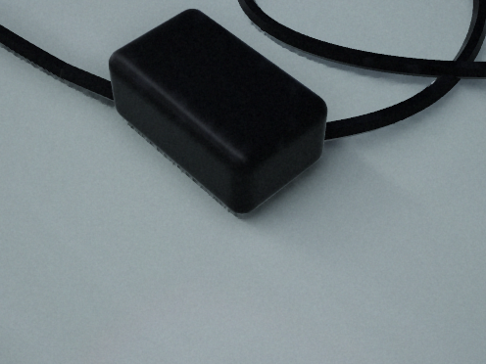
width across the black charger near (256,119): 3.3 centimetres.
real length of the black charger near (256,119): 5.2 centimetres.
